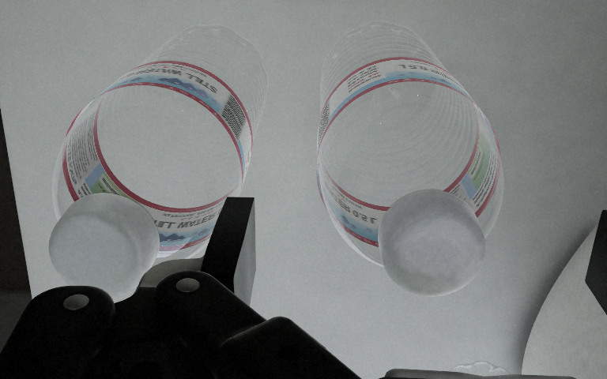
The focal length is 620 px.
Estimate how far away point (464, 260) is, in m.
0.164
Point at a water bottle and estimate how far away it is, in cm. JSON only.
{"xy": [372, 80], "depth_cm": 21.6}
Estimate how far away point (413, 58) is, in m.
0.236
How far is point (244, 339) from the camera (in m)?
0.091
